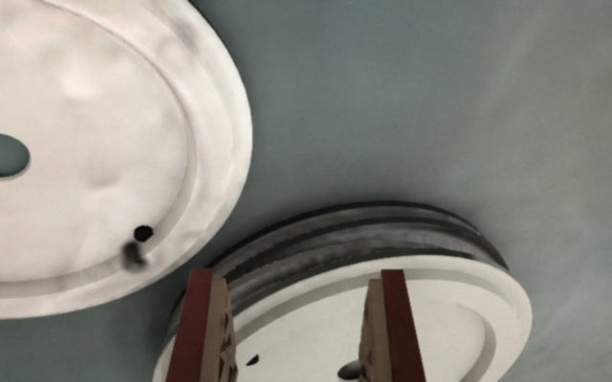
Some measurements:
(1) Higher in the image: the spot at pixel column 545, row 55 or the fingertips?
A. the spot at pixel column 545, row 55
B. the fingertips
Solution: A
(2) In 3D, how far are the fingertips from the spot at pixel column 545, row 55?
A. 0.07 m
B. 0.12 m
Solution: A
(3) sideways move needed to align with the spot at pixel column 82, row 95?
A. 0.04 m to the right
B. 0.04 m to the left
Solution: B
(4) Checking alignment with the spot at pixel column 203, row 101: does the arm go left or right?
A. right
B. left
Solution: B
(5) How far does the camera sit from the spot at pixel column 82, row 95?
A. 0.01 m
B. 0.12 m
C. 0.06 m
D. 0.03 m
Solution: B
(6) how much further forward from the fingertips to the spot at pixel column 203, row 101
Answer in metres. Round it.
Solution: 0.03 m.
